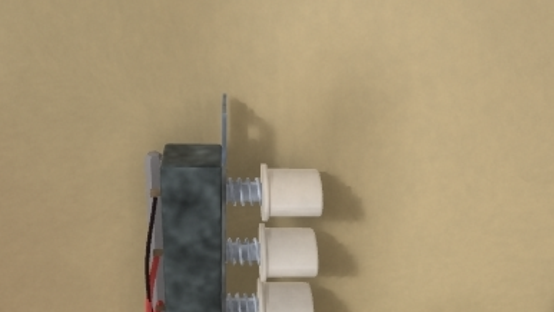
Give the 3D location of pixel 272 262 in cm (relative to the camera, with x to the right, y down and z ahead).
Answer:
(-0.1, 2.7, 17.2)

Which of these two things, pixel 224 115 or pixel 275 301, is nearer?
pixel 224 115

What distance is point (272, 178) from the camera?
6.65 inches

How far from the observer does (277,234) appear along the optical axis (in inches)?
7.06

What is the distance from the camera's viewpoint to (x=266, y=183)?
0.542 feet

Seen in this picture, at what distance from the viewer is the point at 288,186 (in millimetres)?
167

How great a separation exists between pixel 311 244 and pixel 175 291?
0.037 m

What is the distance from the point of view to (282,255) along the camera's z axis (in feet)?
0.568

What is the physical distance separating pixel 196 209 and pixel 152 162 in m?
0.017

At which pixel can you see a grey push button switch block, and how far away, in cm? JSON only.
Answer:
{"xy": [176, 189], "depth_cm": 16.3}

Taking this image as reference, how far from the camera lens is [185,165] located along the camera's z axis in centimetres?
16.1

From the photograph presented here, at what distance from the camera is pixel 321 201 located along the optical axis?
165mm

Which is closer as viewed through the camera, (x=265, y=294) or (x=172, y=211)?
(x=172, y=211)

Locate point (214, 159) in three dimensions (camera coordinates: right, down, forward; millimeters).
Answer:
(-15, 1, 164)

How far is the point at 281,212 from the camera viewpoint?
0.165 m

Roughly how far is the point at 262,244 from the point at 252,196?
1.2 centimetres
